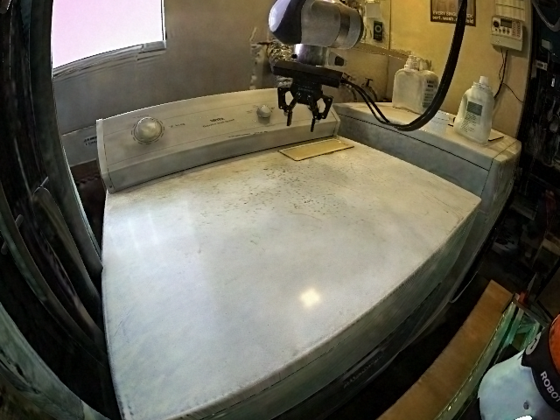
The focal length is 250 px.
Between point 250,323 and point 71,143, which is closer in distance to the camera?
point 250,323

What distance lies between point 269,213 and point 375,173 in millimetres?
295

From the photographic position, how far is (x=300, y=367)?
0.218 metres

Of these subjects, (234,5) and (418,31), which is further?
(418,31)

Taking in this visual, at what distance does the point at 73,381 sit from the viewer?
17.7cm

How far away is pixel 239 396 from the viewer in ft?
0.593

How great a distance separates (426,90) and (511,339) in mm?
925

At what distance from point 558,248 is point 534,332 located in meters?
1.374

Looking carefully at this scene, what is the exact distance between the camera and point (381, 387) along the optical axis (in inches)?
34.53

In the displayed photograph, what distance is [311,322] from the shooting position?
0.244 metres

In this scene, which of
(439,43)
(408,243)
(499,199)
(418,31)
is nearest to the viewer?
(408,243)

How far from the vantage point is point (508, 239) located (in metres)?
1.330

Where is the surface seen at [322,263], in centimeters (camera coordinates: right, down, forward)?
(5.6, 7.1, 32.0)

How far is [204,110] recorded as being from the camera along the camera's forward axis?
61.1 cm

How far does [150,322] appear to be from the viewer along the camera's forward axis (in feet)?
0.775

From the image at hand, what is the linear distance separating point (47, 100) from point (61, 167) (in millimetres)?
81

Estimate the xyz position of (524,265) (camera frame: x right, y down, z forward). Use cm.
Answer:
(167.9, 38.1, 109.2)

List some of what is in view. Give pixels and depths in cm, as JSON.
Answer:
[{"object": "white jug", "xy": [423, 87], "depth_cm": 80.9}, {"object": "beige rectangular slab", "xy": [315, 150], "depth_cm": 68.6}, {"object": "appliance", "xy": [356, 374], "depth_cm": 39.1}, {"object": "white detergent container", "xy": [480, 115], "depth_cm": 53.2}]
